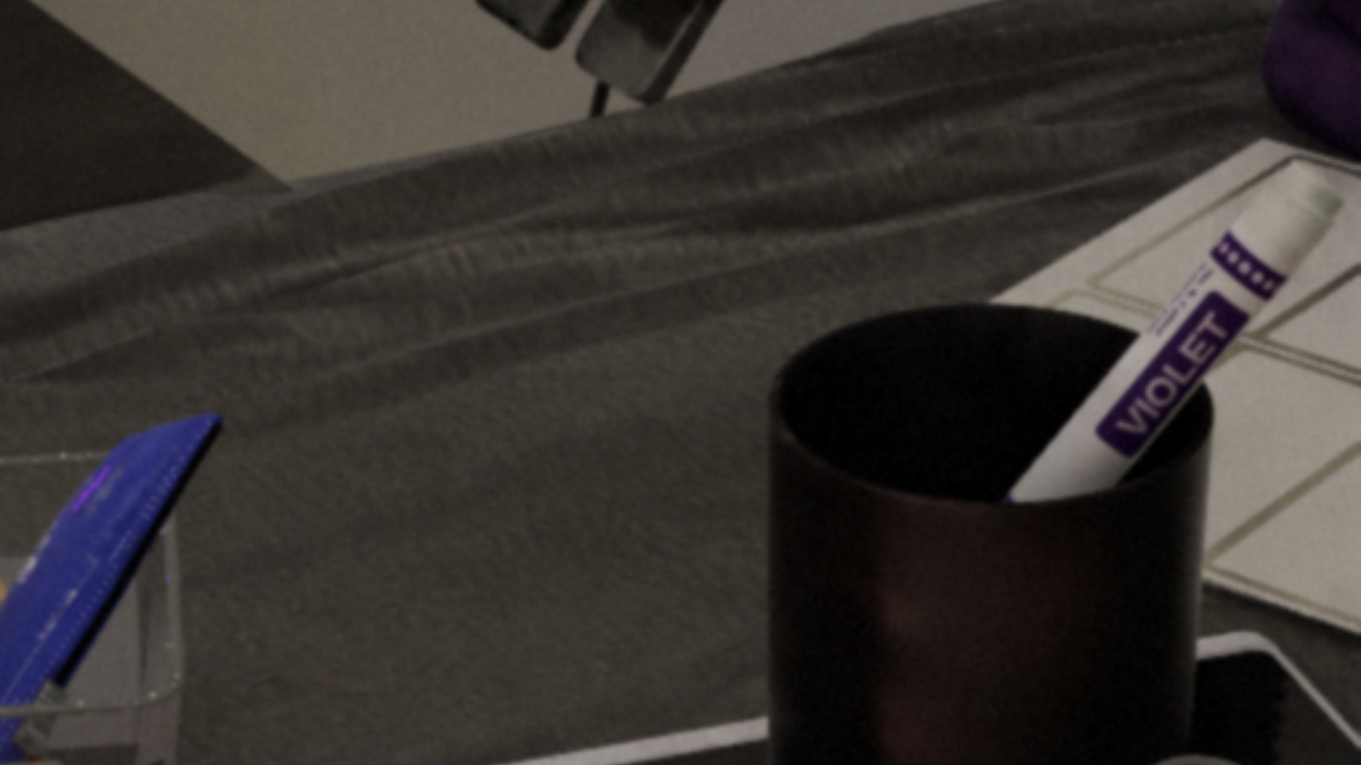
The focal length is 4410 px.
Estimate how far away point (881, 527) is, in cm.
78.9
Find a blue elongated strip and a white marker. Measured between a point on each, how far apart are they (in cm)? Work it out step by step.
Blue elongated strip: at (14, 646), depth ≈ 86.5 cm
White marker: at (1147, 402), depth ≈ 81.3 cm
Gap in the image plane ≈ 22.0 cm
Depth gap = 86.5 - 81.3 = 5.2 cm
Total distance = √(gap in the image plane² + depth gap²) = √(22.0² + 5.2²) = 22.6 cm
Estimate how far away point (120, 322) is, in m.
1.122
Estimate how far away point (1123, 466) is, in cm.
81.9
